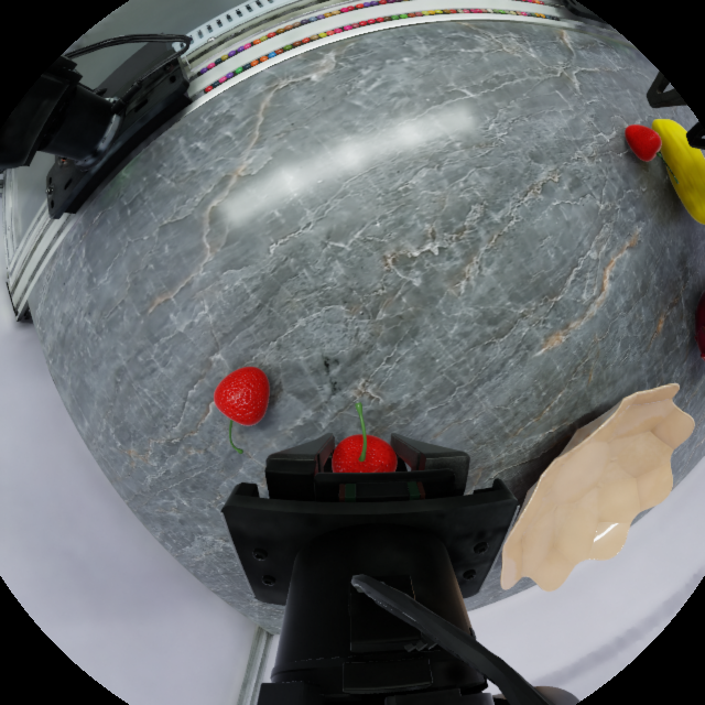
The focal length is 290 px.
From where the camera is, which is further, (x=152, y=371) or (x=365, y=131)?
(x=152, y=371)

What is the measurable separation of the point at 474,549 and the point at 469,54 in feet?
1.07

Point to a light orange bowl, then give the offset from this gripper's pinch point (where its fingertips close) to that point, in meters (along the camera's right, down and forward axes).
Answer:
(597, 495), offset (0.278, 0.105, 0.037)

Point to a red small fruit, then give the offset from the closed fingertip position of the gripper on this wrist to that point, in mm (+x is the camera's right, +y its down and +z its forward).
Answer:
(243,386), offset (-78, -39, -3)

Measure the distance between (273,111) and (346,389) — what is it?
8.62 inches

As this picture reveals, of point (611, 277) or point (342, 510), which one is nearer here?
point (342, 510)

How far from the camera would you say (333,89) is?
5.88 inches

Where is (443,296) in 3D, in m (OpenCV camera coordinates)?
(0.062, -0.038, 0.187)

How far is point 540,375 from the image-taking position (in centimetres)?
19.7

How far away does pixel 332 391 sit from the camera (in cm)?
20.8

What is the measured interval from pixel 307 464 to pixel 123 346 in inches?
8.93

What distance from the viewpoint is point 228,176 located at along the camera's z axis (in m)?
0.17

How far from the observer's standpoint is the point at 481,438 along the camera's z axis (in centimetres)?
21.3

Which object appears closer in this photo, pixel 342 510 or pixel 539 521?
pixel 342 510

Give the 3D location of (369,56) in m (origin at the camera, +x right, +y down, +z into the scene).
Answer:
(0.013, -0.231, 0.138)

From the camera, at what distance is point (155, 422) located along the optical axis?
0.23 metres

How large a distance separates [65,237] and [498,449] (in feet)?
1.59

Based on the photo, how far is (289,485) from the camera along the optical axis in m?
0.10

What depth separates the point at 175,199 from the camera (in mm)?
175
